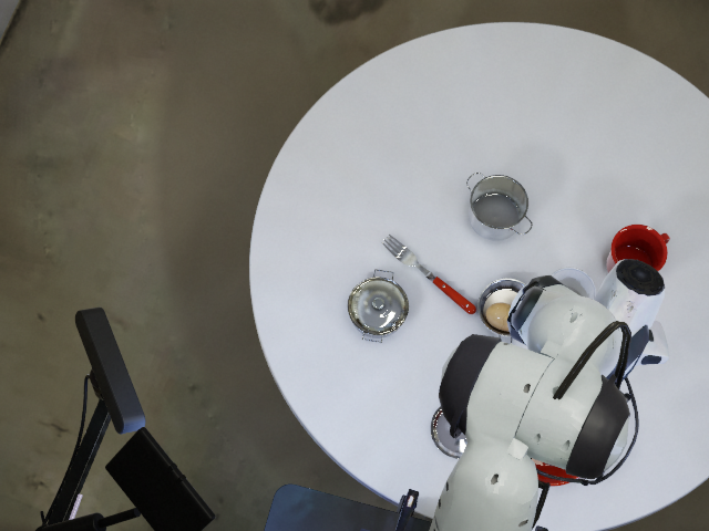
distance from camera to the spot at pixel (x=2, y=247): 332 centimetres
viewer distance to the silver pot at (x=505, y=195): 259 centimetres
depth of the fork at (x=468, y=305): 251 centimetres
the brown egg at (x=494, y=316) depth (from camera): 248 centimetres
